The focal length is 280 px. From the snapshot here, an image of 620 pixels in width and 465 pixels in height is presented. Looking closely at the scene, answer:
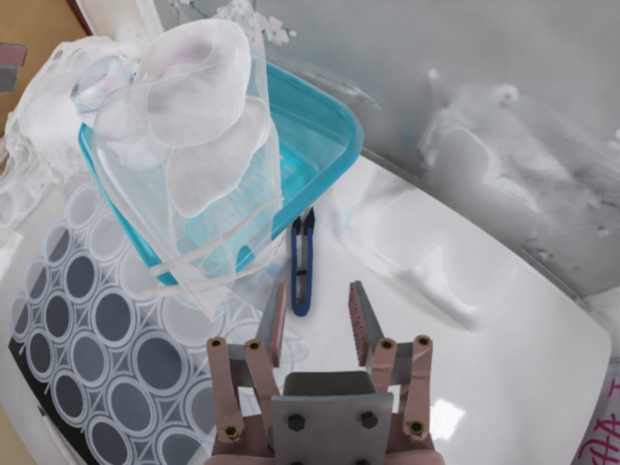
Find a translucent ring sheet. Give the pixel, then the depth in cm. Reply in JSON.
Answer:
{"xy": [111, 436], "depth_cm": 18.4}

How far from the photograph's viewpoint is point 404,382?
12.3cm

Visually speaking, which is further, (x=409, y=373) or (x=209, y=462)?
(x=409, y=373)

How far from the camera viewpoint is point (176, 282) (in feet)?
0.58

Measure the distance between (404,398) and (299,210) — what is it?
0.14m

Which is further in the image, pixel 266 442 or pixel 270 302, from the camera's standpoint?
pixel 270 302

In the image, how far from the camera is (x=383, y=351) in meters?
0.11

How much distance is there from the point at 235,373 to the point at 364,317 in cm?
7.4

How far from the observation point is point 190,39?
0.14 m

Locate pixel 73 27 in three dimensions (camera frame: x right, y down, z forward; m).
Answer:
(-0.570, -0.496, 0.367)

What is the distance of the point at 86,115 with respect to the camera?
19.9 cm

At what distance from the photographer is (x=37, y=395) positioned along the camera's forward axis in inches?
7.42

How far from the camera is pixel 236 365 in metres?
0.12

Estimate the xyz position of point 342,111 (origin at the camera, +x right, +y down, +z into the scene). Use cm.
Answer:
(2.9, -10.8, 23.1)

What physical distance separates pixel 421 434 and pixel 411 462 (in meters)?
0.02

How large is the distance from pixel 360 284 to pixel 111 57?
31.3 centimetres

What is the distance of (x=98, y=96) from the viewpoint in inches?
7.28

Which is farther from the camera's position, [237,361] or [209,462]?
[237,361]
